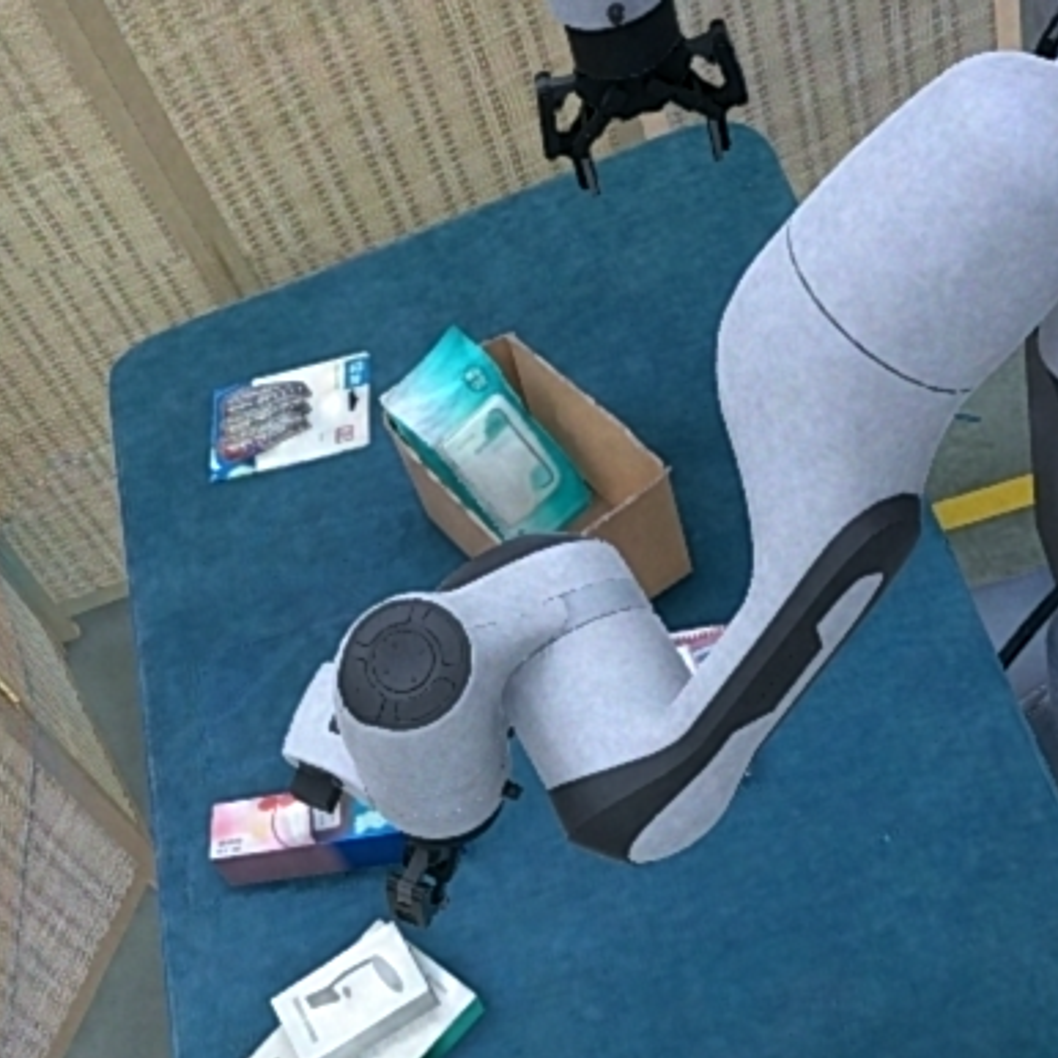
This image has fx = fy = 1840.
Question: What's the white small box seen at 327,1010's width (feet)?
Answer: 0.2

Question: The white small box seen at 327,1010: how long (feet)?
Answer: 0.4

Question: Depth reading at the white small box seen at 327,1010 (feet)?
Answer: 4.5

